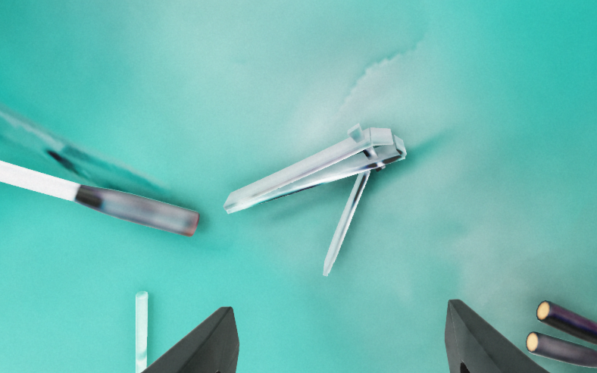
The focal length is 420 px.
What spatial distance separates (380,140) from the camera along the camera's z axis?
0.113m

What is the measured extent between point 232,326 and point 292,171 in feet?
0.149

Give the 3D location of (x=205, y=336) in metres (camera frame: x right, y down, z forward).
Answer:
(-0.018, 0.031, 0.090)

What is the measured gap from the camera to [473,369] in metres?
0.081

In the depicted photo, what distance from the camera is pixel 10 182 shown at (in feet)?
0.398

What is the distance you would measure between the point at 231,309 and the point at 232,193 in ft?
0.134

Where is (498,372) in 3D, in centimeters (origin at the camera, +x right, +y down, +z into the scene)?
(3.5, 3.2, 6.8)

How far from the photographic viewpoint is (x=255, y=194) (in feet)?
0.414

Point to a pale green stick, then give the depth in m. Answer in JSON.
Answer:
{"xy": [141, 346], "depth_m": 0.168}

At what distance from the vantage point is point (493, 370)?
0.229 ft

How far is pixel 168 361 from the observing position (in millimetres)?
81

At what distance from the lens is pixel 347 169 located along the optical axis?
120 millimetres

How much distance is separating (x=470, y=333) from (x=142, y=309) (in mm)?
120

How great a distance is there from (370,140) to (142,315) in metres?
0.106

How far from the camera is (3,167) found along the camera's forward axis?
0.394 feet
